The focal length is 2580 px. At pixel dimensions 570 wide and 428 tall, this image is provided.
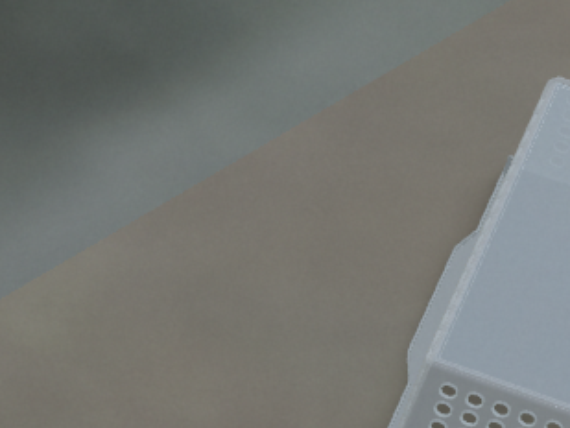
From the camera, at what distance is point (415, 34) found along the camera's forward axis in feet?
8.55

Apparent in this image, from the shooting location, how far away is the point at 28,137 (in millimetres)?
2458

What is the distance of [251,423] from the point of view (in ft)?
3.82

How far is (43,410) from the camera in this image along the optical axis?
1.16 meters

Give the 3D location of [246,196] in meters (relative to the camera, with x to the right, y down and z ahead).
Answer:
(-0.018, -0.008, 1.250)

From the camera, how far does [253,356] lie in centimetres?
118.8

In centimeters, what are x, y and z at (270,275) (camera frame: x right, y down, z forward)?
(-0.7, 2.9, 122.0)

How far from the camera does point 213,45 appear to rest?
100.90 inches

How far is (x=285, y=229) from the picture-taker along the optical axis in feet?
4.07

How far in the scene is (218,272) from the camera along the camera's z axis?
121.8 cm

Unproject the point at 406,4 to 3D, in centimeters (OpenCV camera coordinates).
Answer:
(12.4, -21.3, 263.1)

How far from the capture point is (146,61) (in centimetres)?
253.8
